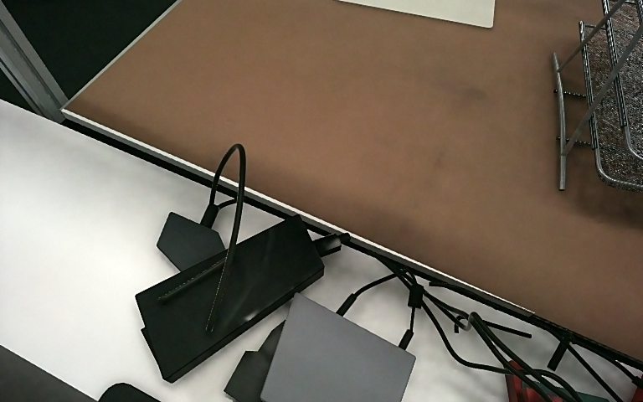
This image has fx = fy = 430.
Tell me the distance from the viewpoint to the silver wire rack seen at [620, 100]. (in millimetres)

511 millimetres

Could you estimate how far the point at [266, 304] is from the camera (millimetres)?

474 millimetres

Q: distance between the silver wire rack seen at [620, 100] and the point at [182, 185] (millimetres)?

565 millimetres

At what distance from the camera does the point at [182, 185] appear (millimetres)?

606 millimetres

Need to know the nearer one: the point at [84, 307] or the point at [274, 157].

the point at [84, 307]

What depth does the camera see the point at [543, 191] at (millimetres)?

603 millimetres

From the camera, how far is the point at [402, 179] (millimetres)?

607 millimetres

